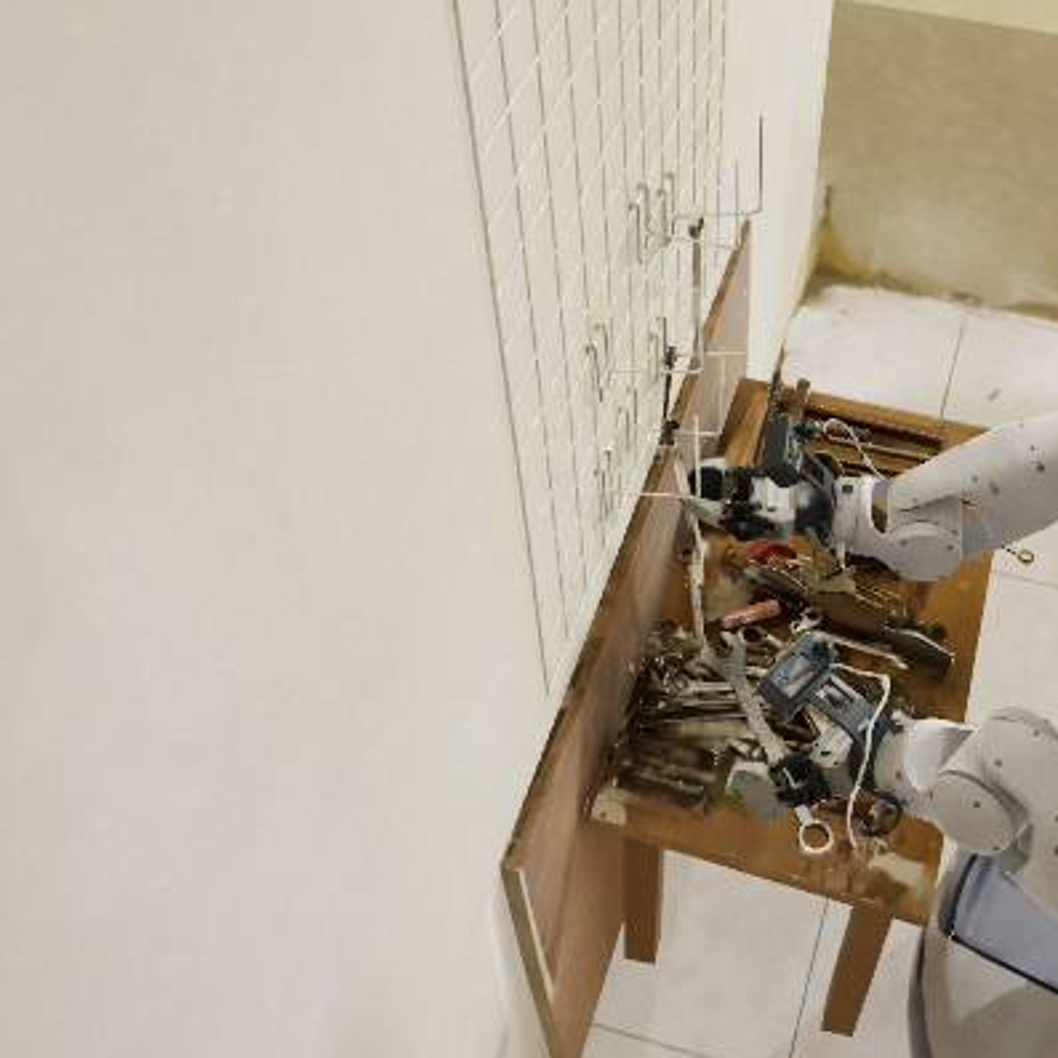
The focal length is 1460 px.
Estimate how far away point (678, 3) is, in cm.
128.7
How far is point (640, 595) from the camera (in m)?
1.627
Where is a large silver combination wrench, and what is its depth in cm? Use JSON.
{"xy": [766, 742], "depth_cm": 154.8}
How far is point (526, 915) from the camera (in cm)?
139.4
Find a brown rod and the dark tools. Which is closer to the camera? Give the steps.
Brown rod: at (920, 438), depth ≈ 184.8 cm
Dark tools: at (672, 766), depth ≈ 153.8 cm
Comparison: 153.8 < 184.8
Closer: dark tools
